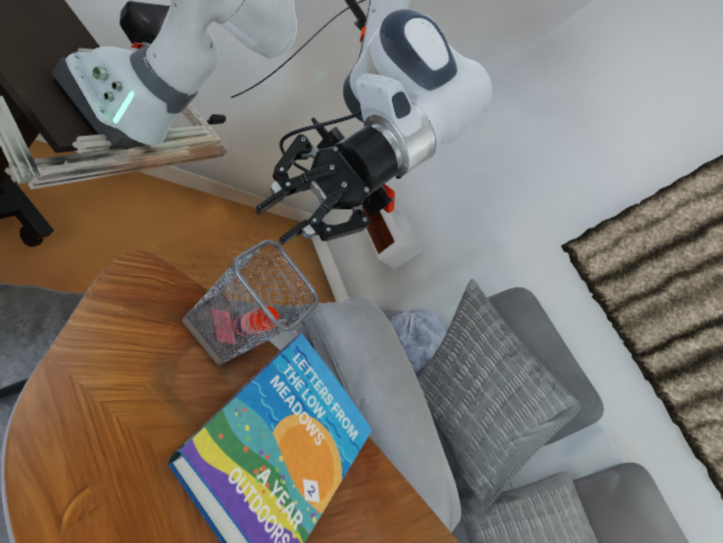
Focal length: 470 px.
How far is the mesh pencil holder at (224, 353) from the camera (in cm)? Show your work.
Physical span ~ 14.8 cm
Edges: (201, 344), (297, 267)
Span in pixels = sqrt((297 - 201)**2 + (344 - 267)**2) = 123 px
Depth = focal length * physical span / span in pixels = 470 * 14.8 / 123 = 56.6 cm
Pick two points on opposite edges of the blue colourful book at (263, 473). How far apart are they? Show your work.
Physical span ~ 23.4 cm
Edges: (210, 526), (346, 393)
Span in pixels = sqrt((346 - 210)**2 + (526 - 393)**2) = 190 px
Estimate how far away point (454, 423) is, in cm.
169.3
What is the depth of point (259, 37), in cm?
85.7
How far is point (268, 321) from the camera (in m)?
0.53
